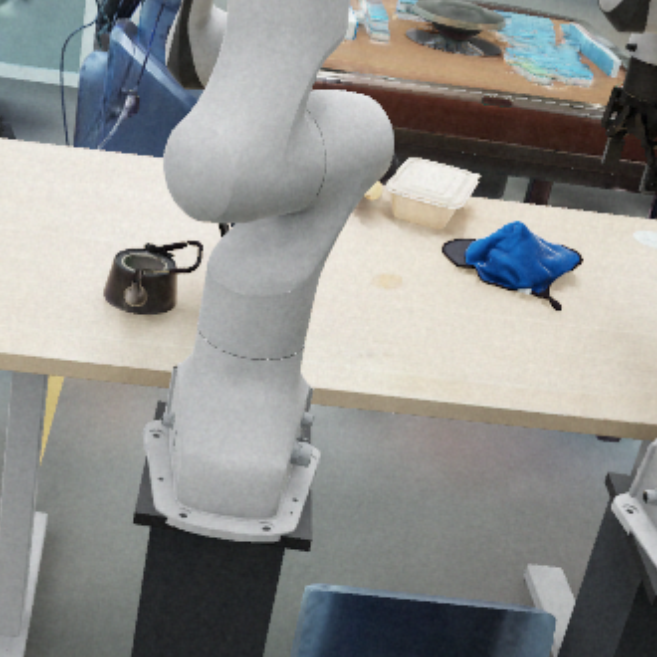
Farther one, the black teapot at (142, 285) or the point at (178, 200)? The black teapot at (142, 285).
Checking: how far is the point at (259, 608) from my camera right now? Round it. 1.3 m.
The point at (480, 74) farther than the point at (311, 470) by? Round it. 1.5 m.
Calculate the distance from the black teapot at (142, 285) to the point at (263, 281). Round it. 0.4 m.
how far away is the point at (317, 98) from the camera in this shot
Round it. 1.1 m.
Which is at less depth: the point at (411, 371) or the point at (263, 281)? The point at (263, 281).
